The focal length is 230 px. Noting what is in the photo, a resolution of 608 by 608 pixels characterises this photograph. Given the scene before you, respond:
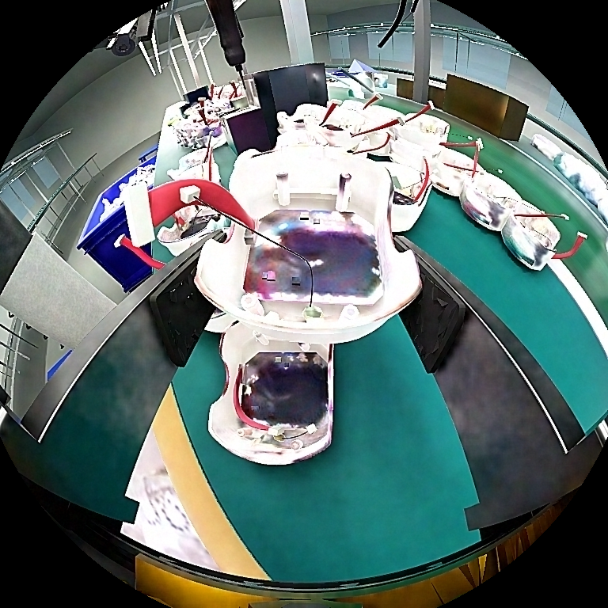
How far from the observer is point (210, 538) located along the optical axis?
5.98 inches

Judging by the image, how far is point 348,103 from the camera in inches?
11.82

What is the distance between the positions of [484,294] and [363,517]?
0.199 meters

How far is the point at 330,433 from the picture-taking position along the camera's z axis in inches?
3.81

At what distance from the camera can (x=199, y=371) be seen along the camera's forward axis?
16.1 cm

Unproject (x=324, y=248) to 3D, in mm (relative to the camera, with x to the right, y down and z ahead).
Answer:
(9, -24, 96)

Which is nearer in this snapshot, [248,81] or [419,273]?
[419,273]

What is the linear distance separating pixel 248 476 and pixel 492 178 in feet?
1.331

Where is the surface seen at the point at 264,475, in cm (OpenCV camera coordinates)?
(-2.6, 11.2, 11.9)

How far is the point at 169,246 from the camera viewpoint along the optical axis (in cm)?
19.2

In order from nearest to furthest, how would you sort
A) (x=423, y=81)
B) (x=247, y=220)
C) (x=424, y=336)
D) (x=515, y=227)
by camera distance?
1. (x=424, y=336)
2. (x=247, y=220)
3. (x=515, y=227)
4. (x=423, y=81)

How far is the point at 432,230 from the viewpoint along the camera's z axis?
0.202m

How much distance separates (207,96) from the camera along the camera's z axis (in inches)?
34.36

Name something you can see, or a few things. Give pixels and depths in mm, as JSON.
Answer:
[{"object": "black cylinder", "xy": [236, 57], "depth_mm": 202}, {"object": "white housing", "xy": [287, 253], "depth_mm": 94}, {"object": "big carton", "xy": [469, 107], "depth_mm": 368}]

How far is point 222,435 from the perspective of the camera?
0.108 meters

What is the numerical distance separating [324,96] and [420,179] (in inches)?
10.25

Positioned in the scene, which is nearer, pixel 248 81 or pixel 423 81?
pixel 248 81

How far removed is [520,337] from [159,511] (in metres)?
0.505
